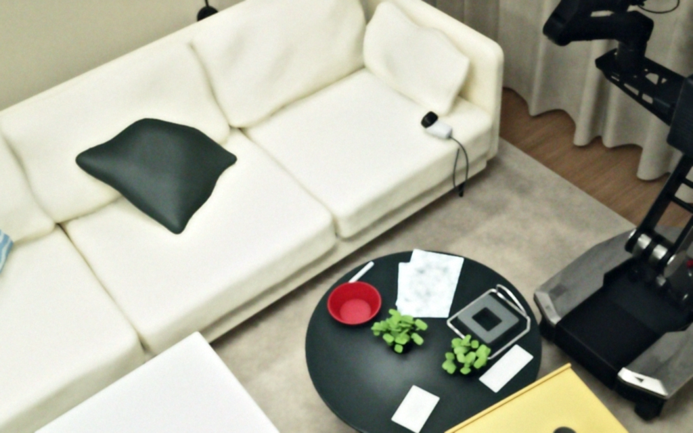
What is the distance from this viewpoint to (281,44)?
2.961m

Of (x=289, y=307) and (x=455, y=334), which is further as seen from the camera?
(x=289, y=307)

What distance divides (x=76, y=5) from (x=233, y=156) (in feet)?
2.455

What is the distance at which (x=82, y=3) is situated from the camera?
9.065 ft

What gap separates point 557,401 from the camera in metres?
2.132

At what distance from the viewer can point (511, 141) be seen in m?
3.580

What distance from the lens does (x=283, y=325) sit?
9.706 ft

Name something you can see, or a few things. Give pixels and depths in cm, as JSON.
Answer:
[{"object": "grey square holder", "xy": [503, 331], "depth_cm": 227.9}, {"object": "red dish", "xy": [357, 305], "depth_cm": 242.4}, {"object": "papers", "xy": [435, 292], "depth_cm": 243.4}, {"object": "pot plant", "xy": [467, 360], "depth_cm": 216.5}, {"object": "white rectangular card", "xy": [508, 367], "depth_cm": 223.2}]

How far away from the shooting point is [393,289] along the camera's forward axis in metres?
2.465

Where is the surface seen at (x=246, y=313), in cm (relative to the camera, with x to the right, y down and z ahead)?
(-35.2, 34.2, 279.9)

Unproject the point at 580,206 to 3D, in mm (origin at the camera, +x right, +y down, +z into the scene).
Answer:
(961, -40, 3255)

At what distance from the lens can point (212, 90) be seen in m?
2.970

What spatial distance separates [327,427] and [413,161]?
0.983 metres

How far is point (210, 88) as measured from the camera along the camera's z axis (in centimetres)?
294.8

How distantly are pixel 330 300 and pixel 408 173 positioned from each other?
0.686m

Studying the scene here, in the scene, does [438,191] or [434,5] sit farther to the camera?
[434,5]

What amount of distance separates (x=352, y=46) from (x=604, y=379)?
1.566 meters

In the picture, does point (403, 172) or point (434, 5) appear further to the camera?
point (434, 5)
